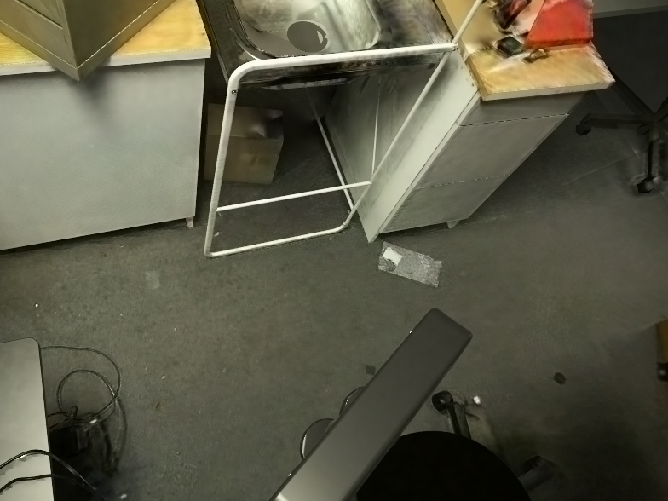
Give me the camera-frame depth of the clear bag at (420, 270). 7.1 ft.
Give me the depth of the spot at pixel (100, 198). 5.3 ft.
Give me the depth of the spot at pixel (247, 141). 6.2 ft.
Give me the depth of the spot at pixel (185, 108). 4.5 ft.
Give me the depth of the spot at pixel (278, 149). 6.4 ft.
